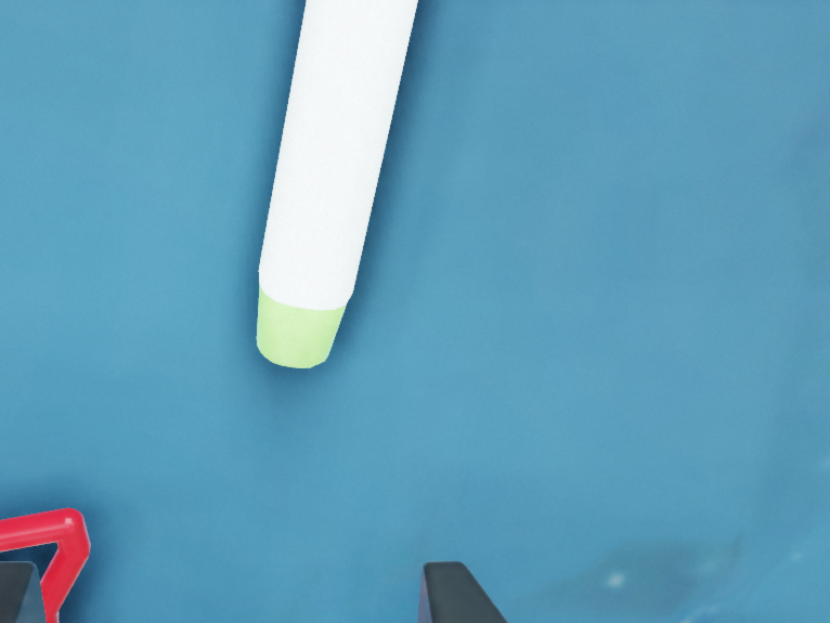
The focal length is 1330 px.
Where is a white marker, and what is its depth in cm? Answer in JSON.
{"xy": [319, 262], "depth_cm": 15.3}
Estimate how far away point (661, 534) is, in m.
0.20
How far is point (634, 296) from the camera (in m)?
0.17
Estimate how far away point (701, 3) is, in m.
0.15
